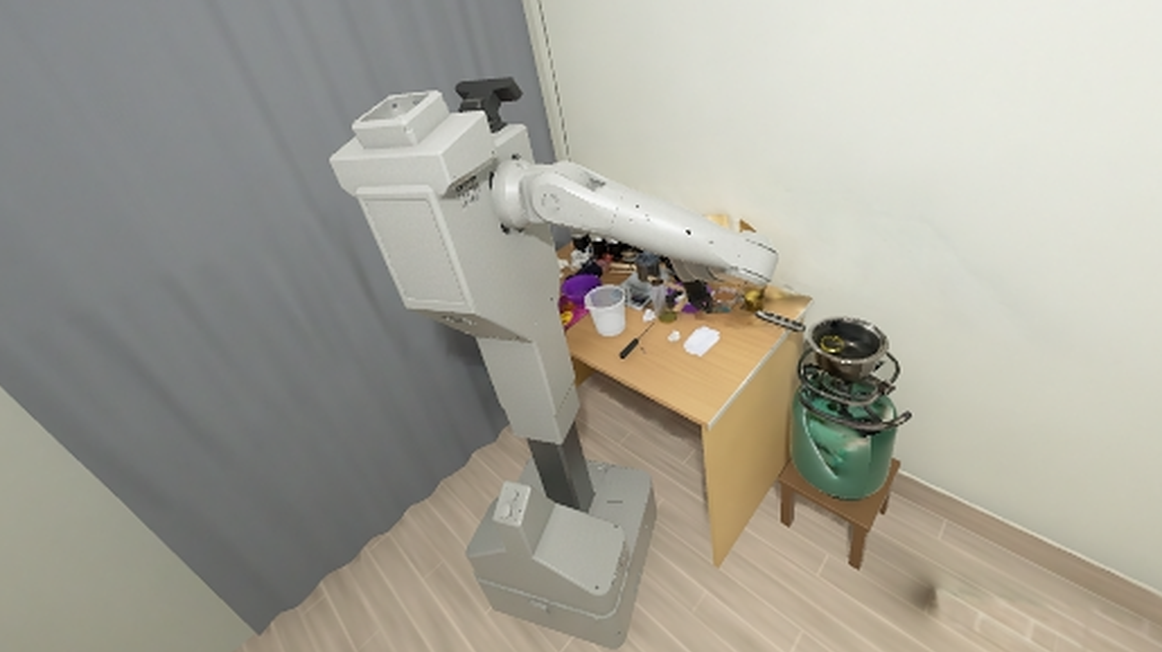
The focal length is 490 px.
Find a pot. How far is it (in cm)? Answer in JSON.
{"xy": [844, 366], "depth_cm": 138.1}
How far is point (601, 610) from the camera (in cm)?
140.2
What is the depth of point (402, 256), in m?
0.983
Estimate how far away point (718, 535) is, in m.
1.639
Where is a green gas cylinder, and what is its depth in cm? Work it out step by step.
Position in the image: (829, 454)
Edge pixels: (845, 500), (853, 379)
Size in the image = √((853 - 845)² + (500 - 379)²) = 121 px
Real size ≈ 38.4 cm
Depth = focal length × real size / size in the image = 490 × 38.4 / 121 = 155.5 cm
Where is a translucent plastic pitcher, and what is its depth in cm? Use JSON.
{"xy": [608, 319], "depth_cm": 164.5}
